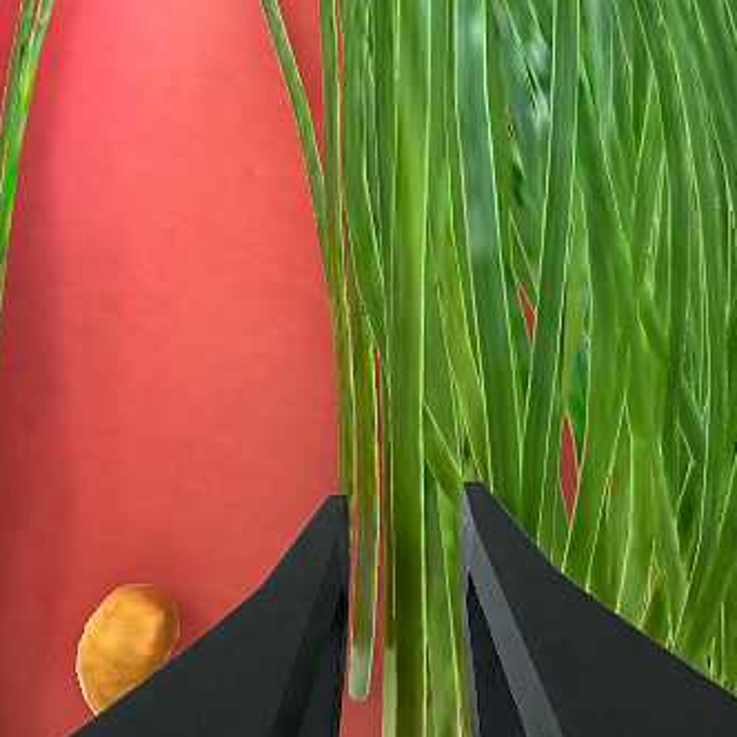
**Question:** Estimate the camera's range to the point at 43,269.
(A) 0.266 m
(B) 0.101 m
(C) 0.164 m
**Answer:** C

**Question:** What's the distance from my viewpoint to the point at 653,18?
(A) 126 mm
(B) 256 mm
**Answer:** A

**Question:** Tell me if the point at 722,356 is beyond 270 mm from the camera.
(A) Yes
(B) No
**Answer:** B

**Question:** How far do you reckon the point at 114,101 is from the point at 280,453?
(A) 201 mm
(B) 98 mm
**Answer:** B

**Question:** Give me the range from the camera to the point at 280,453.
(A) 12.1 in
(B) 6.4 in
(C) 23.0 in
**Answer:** B

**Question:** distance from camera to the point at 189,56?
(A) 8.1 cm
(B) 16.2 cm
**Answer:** B

